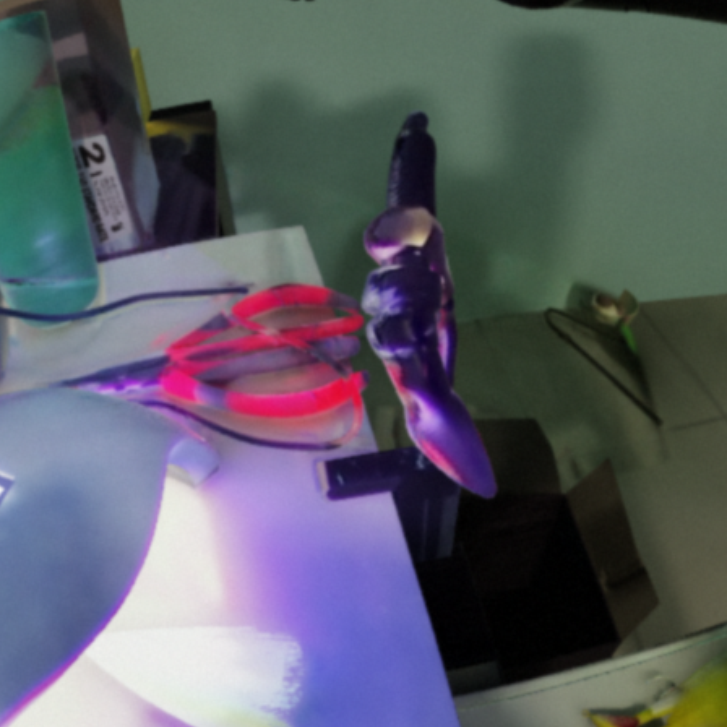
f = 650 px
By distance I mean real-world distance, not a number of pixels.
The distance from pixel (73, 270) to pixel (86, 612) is 10.1 inches.
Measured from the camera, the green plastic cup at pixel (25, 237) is 12.8 inches away.
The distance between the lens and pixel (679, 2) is 10.1 inches.
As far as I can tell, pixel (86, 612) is 6.4 inches from the camera.
